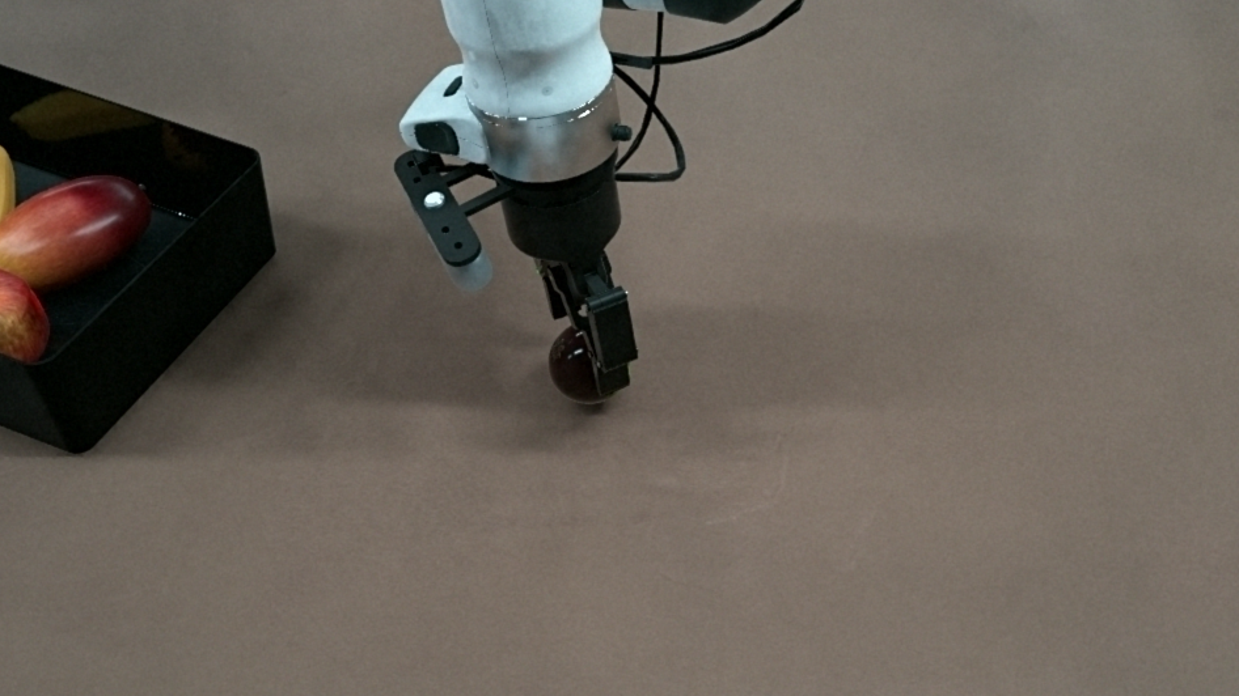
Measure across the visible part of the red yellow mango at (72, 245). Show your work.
True size ~ 6.8 cm
Endpoints: (45, 191), (88, 277)
Apparent size = sqrt((88 - 45)**2 + (277 - 191)**2) = 96 px
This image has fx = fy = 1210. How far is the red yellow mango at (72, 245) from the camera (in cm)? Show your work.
Distance from the camera = focal length * true size / apparent size = 1210 * 6.8 / 96 = 85.7 cm
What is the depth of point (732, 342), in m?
0.958
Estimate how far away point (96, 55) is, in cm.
111.3
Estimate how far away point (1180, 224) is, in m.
1.120
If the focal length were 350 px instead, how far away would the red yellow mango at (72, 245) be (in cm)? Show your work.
Distance from the camera = focal length * true size / apparent size = 350 * 6.8 / 96 = 24.8 cm
